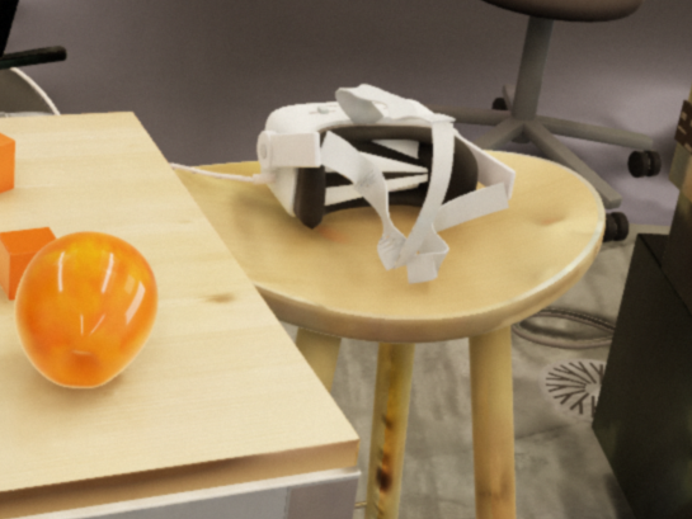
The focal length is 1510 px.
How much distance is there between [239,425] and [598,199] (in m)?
0.62

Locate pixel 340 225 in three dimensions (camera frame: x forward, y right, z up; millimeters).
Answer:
(1313, -4, 30)

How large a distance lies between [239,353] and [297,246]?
37.6cm

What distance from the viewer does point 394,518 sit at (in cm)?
166.7

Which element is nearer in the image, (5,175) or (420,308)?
(5,175)

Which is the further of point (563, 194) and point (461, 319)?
point (563, 194)

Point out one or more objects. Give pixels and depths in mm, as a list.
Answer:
- toy fruit (57, 310): 794 mm
- white vr headset (436, 171): 1156 mm
- white cable (257, 178): 1292 mm

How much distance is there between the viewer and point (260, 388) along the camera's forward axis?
2.804ft

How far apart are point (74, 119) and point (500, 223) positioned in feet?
1.30

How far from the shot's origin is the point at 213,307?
92.8 cm

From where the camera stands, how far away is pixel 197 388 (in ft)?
2.78

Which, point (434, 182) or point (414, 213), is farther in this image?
point (414, 213)

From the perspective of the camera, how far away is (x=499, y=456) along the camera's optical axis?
4.410ft

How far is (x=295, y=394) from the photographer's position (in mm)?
854

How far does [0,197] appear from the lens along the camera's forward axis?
1024 millimetres

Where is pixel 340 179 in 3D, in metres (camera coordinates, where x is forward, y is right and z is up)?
(1.285, -0.004, 0.068)

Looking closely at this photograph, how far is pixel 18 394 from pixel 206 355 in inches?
4.47

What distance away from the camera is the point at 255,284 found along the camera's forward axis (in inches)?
45.81
